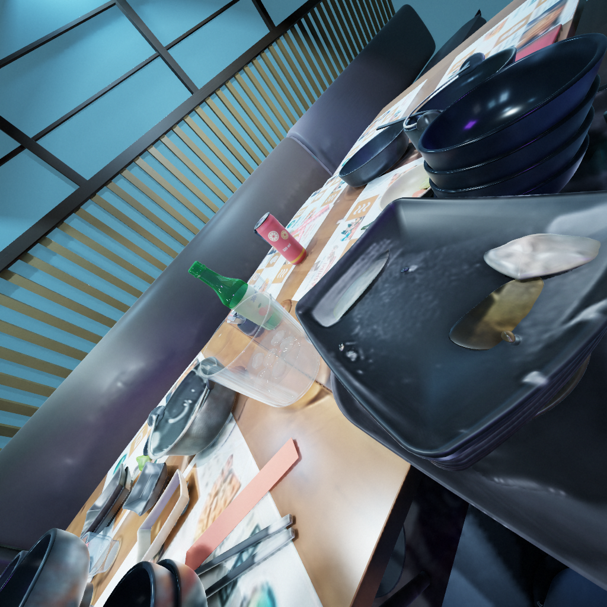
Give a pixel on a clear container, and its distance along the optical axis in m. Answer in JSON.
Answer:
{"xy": [252, 331], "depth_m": 0.355}

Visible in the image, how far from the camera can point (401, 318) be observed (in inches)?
5.61

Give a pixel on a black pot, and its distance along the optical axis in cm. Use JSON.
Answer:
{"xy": [201, 395], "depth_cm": 46.6}

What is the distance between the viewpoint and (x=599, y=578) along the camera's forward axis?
0.096m

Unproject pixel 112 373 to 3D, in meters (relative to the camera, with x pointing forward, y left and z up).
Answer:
(1.087, 1.021, -0.376)

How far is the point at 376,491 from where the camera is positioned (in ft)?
0.579

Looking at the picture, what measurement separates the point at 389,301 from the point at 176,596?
302mm

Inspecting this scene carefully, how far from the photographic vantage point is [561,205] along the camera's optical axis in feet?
0.342

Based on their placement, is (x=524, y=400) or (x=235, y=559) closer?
(x=524, y=400)

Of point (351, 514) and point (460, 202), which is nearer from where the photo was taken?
point (460, 202)

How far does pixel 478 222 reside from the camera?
0.138m

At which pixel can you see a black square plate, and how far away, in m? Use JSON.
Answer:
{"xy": [511, 316], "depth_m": 0.100}

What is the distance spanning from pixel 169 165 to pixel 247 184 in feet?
1.594

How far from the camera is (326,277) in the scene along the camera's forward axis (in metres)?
0.196

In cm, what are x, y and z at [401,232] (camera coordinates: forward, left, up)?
(18.3, -8.8, 6.4)

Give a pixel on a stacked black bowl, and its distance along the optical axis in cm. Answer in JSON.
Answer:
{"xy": [572, 62], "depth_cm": 16.0}

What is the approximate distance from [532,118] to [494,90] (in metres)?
0.107

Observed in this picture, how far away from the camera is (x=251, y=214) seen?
1.430m

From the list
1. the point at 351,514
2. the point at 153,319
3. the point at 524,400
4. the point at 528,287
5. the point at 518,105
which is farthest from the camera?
the point at 153,319

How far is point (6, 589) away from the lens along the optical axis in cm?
18.3

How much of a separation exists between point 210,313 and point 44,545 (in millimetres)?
1153

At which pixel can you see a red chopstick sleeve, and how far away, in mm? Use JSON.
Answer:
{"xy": [280, 467], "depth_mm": 240}
